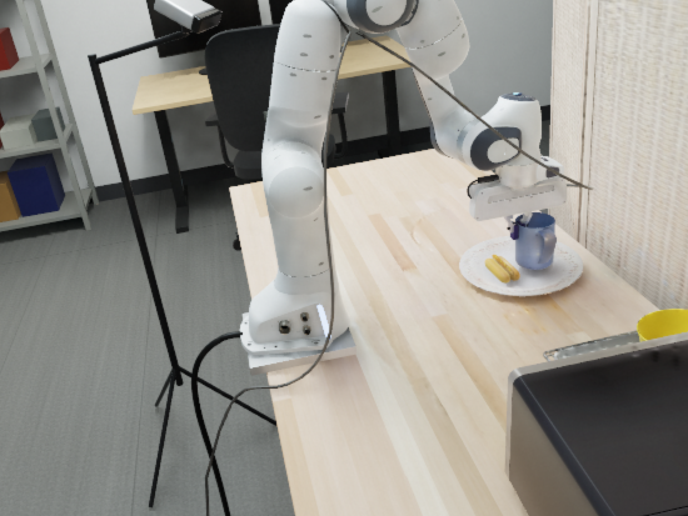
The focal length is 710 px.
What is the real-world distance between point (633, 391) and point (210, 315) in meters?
2.362

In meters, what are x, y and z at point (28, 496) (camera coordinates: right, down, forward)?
(-0.999, 0.755, 2.198)

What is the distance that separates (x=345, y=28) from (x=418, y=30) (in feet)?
0.412

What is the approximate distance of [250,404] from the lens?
2487mm

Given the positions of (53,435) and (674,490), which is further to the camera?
(53,435)

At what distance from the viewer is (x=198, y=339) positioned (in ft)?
9.468

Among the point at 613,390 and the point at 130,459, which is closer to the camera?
the point at 613,390

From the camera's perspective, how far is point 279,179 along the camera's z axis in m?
1.160

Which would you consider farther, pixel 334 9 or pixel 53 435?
pixel 53 435

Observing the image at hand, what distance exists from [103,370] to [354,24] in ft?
6.806

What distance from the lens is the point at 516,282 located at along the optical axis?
152.5 cm

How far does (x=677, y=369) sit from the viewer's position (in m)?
0.892

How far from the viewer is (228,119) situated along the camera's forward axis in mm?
3073

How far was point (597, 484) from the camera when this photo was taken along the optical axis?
0.752 m

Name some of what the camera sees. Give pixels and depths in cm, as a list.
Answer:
- blue mug (533, 239): 150.1 cm

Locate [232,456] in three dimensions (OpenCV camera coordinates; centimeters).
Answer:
(-36.1, 63.8, 226.6)

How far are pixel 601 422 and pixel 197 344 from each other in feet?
7.286

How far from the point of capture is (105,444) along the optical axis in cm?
237.8
